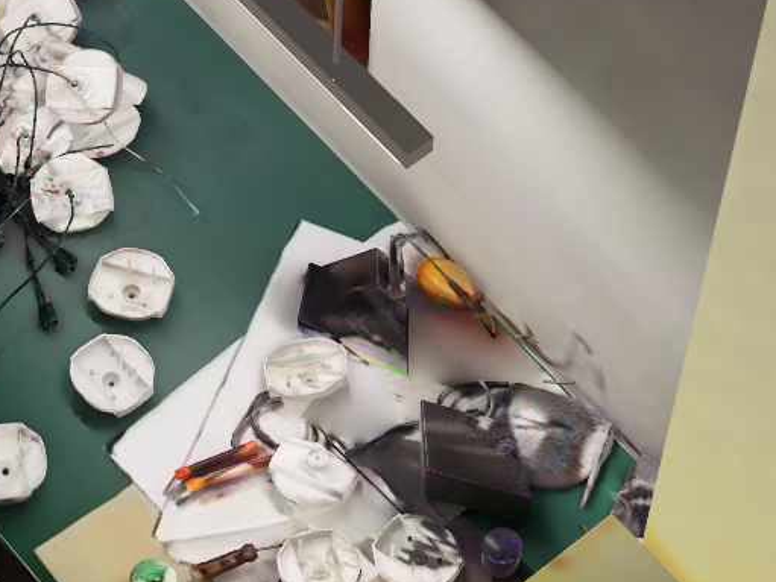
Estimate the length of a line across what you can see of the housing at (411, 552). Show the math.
Real span ~ 11.5 cm
Edge pixels: (382, 530), (451, 581)
Span in pixels = sqrt((451 - 382)**2 + (581 - 530)**2) = 86 px
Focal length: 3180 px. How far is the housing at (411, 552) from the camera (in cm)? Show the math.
Distance from the camera = focal length * real span / span in pixels = 3180 * 11.5 / 86 = 425.2 cm
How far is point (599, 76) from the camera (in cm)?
369.0
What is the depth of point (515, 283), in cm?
421.4
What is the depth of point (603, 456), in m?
4.183
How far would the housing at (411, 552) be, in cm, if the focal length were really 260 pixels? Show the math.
Distance from the camera = focal length * real span / span in pixels = 260 * 11.5 / 86 = 34.8 cm
